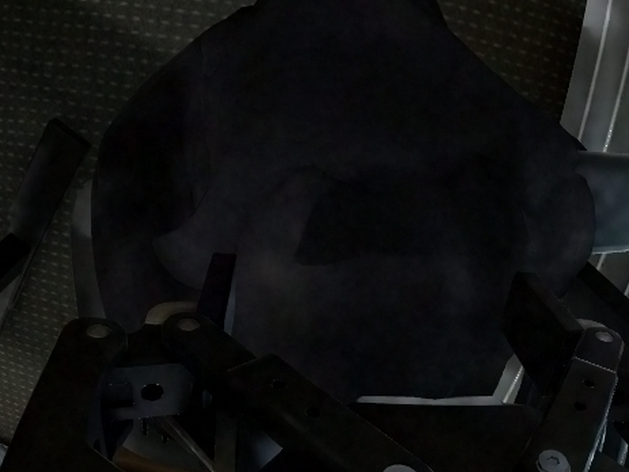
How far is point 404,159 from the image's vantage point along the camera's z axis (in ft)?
0.653

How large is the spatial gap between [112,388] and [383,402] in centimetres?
5.7

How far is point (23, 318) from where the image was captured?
1.082 metres

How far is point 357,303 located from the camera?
19.3 centimetres

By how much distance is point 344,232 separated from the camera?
0.644 feet

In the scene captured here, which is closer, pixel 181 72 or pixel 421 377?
pixel 421 377

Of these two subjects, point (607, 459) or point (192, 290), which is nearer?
point (607, 459)

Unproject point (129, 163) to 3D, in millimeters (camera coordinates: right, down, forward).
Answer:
(-91, -35, 245)

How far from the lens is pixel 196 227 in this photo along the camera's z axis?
0.626 feet

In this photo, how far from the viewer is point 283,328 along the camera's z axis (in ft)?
0.621

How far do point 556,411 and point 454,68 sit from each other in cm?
16.7

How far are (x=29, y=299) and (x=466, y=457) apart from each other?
119.1 cm

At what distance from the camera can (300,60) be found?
21.4cm

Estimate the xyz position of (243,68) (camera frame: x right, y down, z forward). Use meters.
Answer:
(-0.030, -0.071, 0.213)

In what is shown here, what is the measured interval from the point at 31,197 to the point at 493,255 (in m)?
0.915

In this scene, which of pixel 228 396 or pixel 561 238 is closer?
pixel 228 396

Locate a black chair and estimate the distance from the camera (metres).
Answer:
(624,198), 0.235 metres

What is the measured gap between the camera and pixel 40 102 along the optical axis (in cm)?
88.3
